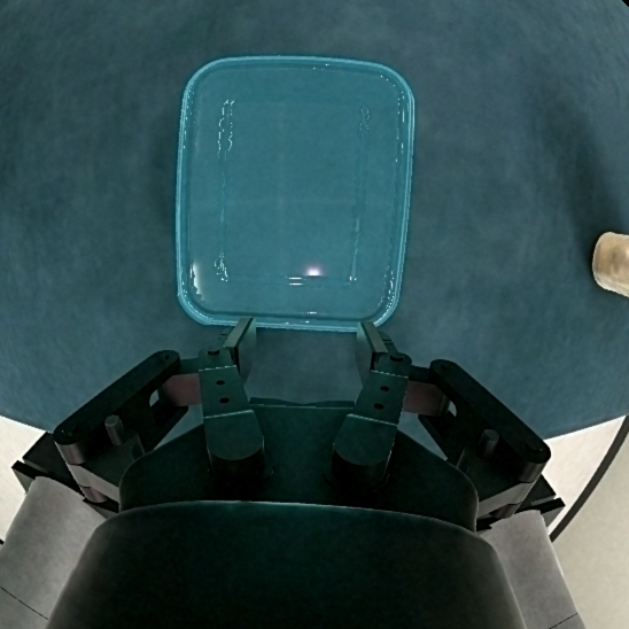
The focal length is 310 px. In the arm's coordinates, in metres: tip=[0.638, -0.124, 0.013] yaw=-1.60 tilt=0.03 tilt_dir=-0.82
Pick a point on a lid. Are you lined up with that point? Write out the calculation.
Lid: pixel (320, 216)
Going straight down, the gripper lands at: (306, 329)
Offset right in the image ≈ 0.005 m
Offset up in the image ≈ 0.060 m
Image right, in the arm's axes = (cos(yaw), sin(yaw)) = (cos(-1.60), sin(-1.60)) = (-0.029, -1.000)
Image up, in the arm's axes = (-sin(yaw), cos(yaw)) = (1.000, -0.029)
Move = offset right × image right + offset up × image up = 0.005 × (-0.029, -1.000) + 0.060 × (1.000, -0.029) = (0.060, -0.007) m
Goal = tip + move = (0.638, -0.124) + (0.060, -0.007) = (0.698, -0.131) m
Distance to move = √(0.060² + (-0.007)²) = 0.060 m
Lined up (within 0.02 m)? 0.060 ≥ 0.02, so no
